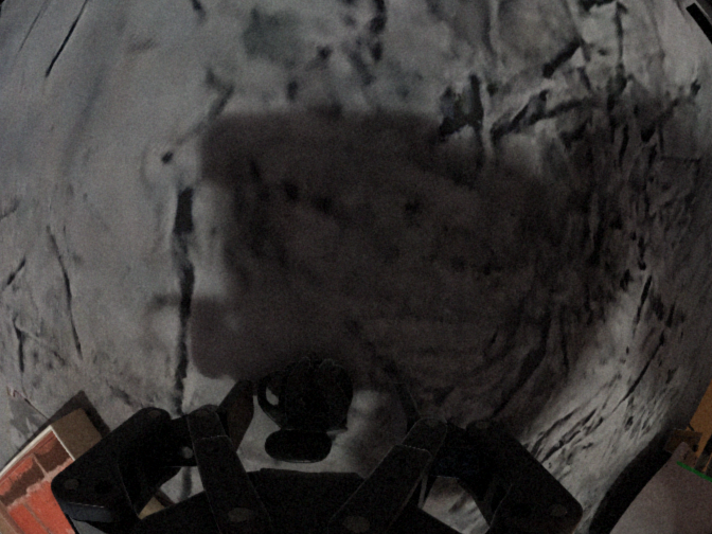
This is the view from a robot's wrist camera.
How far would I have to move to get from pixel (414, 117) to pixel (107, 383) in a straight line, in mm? 249 millimetres.
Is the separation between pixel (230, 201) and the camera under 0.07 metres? No.
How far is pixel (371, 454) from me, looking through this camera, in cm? 16.6 centimetres.
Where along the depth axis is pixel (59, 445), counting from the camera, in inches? 5.5 inches.
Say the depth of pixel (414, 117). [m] 0.145 metres.
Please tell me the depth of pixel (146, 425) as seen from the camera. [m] 0.084 metres.
